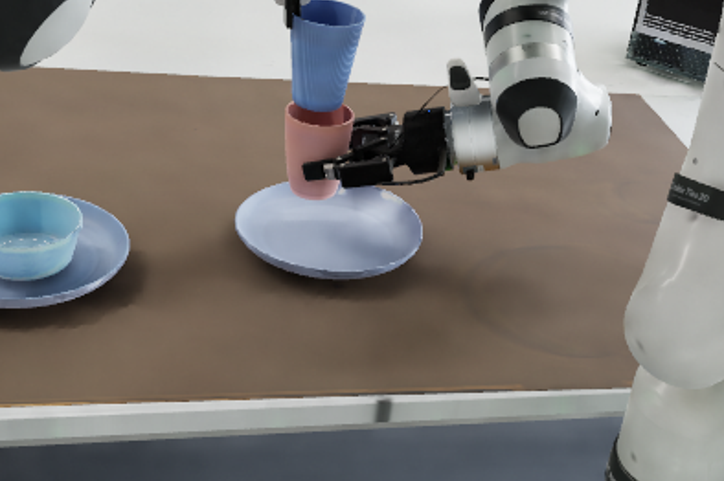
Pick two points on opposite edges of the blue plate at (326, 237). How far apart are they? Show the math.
Physical size ≈ 22.1 cm
Endpoints: (237, 230), (422, 230)
Apparent size = 422 − 237 = 185 px
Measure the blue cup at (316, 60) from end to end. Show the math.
Physical size ≈ 12.7 cm
Endpoints: (303, 108), (333, 0)
Apparent size = √((333 − 303)² + (108 − 0)²) = 112 px
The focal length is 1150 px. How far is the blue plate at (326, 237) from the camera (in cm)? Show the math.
Depth = focal length × physical size ÷ apparent size = 1150 × 22.1 ÷ 185 = 137.4 cm
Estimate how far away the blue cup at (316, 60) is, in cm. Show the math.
Depth = focal length × physical size ÷ apparent size = 1150 × 12.7 ÷ 112 = 130.4 cm
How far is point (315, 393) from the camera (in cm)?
112.6
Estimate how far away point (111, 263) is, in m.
1.256
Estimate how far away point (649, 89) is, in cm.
198.8
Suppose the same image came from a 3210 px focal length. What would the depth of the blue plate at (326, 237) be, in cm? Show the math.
Depth = focal length × physical size ÷ apparent size = 3210 × 22.1 ÷ 185 = 383.5 cm
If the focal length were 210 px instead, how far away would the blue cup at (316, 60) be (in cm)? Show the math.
Depth = focal length × physical size ÷ apparent size = 210 × 12.7 ÷ 112 = 23.8 cm
